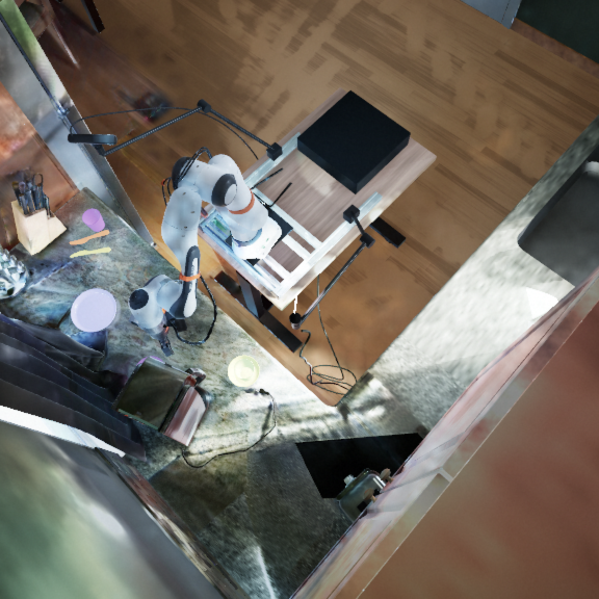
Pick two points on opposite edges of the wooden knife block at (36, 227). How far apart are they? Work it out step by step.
True span: about 22.9 cm
Edges: (13, 200), (49, 242)
Apparent span = sqrt((49 - 13)^2 + (242 - 200)^2) = 55 px
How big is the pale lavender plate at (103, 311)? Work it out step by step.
True span: about 18.3 cm
Edges: (70, 310), (116, 310)
Apparent span = 116 - 70 = 46 px
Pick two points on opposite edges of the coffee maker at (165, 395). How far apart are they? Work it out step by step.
True span: about 20.0 cm
Edges: (150, 427), (179, 369)
Apparent span = sqrt((179 - 150)^2 + (427 - 369)^2) = 65 px
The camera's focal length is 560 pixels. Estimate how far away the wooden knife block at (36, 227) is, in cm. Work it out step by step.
Distance from the camera = focal length * true span / apparent span = 560 * 22.9 / 55 = 233.2 cm
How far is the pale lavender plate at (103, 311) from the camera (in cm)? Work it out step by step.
Distance from the camera = focal length * true span / apparent span = 560 * 18.3 / 46 = 222.8 cm
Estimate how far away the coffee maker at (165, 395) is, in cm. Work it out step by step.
Distance from the camera = focal length * true span / apparent span = 560 * 20.0 / 65 = 172.3 cm
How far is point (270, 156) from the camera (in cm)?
252.8
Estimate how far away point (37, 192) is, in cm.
216.8
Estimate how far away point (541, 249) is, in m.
2.450
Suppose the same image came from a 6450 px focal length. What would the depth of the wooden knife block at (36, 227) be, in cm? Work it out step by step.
Distance from the camera = focal length * true span / apparent span = 6450 * 22.9 / 55 = 2685.5 cm
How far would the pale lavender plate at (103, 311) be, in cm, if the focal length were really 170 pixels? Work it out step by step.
Distance from the camera = focal length * true span / apparent span = 170 * 18.3 / 46 = 67.6 cm
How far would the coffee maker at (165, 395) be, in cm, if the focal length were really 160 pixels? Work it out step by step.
Distance from the camera = focal length * true span / apparent span = 160 * 20.0 / 65 = 49.2 cm
